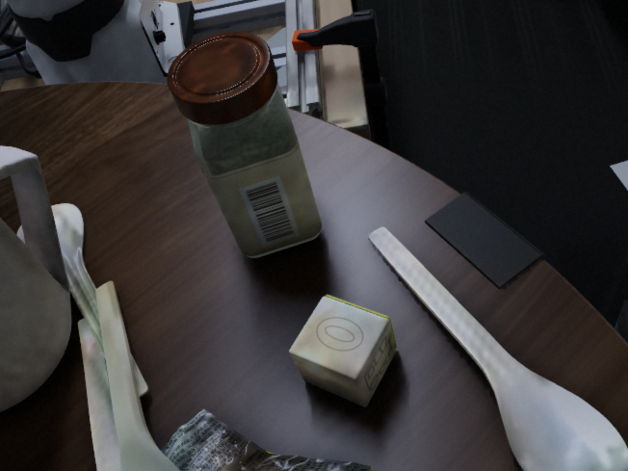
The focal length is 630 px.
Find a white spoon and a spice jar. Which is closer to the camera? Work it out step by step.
White spoon: at (557, 417), depth ≈ 24.0 cm
Spice jar: at (270, 193), depth ≈ 28.3 cm
Comparison: 24.0 < 28.3
Closer to the camera: white spoon
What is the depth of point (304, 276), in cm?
30.7
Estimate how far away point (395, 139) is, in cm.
174.4
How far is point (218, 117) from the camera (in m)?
0.245
